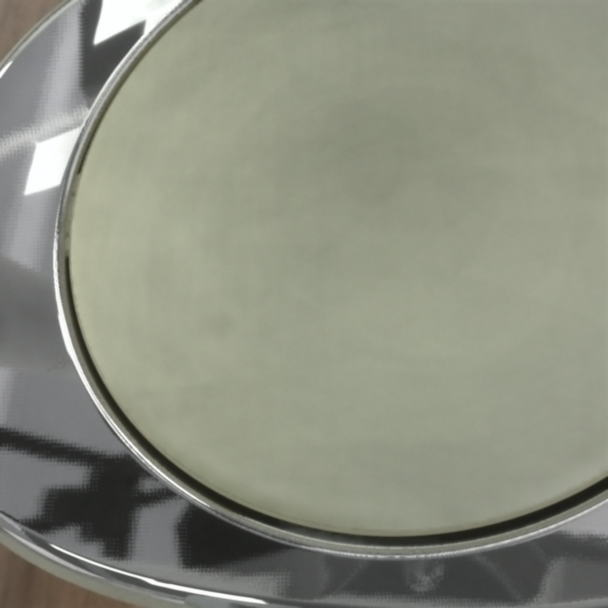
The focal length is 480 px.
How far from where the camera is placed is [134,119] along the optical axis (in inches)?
3.33

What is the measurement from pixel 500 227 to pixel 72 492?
0.223ft

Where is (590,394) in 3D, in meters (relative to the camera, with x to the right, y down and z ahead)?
(0.033, 0.010, 0.055)

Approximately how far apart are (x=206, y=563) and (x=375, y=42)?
0.080 m

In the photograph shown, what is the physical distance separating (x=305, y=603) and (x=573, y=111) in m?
0.072

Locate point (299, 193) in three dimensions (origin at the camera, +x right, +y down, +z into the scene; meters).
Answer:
(-0.001, -0.017, 0.072)

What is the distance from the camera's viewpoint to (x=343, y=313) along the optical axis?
65mm

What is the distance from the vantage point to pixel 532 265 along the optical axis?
2.41 inches

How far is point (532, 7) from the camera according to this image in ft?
0.240

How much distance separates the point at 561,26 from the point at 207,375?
0.239 ft

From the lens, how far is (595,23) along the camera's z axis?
70 millimetres

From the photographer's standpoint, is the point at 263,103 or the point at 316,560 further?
the point at 263,103

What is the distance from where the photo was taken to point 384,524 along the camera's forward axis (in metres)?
0.056

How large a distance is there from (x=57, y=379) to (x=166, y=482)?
0.95 inches

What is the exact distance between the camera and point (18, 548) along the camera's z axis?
0.065m

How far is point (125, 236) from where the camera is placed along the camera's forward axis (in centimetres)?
7.7

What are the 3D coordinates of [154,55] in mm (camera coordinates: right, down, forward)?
(-28, -46, 88)

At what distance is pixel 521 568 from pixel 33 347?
0.238 ft

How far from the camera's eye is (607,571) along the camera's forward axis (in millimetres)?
50
